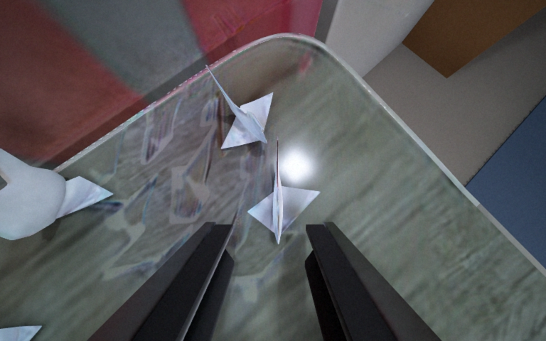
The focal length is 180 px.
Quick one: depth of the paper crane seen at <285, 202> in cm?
12.1 centimeters
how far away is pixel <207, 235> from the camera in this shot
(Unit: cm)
6.7 centimeters
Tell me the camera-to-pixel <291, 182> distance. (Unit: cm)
12.5 centimeters
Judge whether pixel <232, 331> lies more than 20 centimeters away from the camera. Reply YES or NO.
NO
